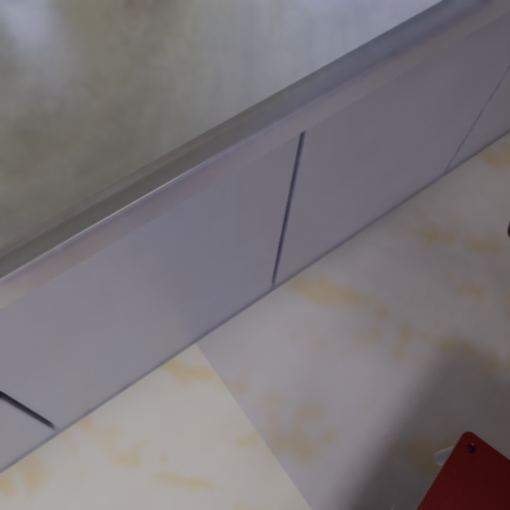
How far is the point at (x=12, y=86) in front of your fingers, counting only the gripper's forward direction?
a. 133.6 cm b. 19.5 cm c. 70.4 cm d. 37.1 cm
d
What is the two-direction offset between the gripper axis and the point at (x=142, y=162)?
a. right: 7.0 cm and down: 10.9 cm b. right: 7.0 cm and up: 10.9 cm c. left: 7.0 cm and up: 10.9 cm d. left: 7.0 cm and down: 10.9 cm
d
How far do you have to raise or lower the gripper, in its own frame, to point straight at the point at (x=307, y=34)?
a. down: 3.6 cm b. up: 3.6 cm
a
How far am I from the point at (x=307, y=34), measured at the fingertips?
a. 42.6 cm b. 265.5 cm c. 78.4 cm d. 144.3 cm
a
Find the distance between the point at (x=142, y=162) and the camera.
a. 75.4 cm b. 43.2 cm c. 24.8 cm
b
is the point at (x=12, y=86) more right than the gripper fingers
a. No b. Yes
a
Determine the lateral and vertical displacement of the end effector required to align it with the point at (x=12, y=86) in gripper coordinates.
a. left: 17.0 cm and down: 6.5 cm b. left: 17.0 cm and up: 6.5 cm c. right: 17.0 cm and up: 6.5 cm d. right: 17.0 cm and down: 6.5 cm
a
